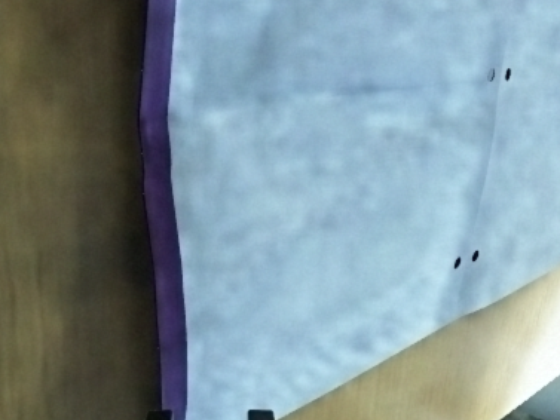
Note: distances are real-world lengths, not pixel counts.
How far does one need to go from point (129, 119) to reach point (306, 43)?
0.081 m

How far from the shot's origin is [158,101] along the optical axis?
0.186 metres

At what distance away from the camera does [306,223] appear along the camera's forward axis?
25.8 centimetres

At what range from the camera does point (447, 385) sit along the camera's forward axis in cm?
41.1

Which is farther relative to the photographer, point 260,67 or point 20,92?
point 260,67

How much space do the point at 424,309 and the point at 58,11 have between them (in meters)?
0.265

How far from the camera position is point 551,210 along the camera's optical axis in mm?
466

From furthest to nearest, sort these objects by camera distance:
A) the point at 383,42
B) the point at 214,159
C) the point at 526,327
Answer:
the point at 526,327 > the point at 383,42 > the point at 214,159

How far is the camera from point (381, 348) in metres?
0.333

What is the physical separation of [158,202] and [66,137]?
35 mm

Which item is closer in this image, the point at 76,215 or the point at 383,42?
the point at 76,215

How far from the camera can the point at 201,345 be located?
0.216 m

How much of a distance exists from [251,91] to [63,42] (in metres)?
0.074

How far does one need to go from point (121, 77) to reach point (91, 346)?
88 mm

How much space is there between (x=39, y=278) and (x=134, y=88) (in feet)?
0.216

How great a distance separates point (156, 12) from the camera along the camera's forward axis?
174 millimetres

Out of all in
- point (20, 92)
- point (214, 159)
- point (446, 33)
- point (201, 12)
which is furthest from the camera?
point (446, 33)

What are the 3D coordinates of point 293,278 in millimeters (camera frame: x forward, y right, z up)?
(258, 5, -29)

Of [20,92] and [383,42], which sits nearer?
[20,92]

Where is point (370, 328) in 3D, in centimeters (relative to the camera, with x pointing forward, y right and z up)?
(31.6, 4.6, -6.2)

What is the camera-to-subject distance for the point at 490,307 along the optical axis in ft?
1.418

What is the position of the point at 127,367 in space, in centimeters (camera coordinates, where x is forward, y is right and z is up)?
(20.8, -5.4, -5.6)

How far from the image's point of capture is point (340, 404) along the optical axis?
31.9 centimetres
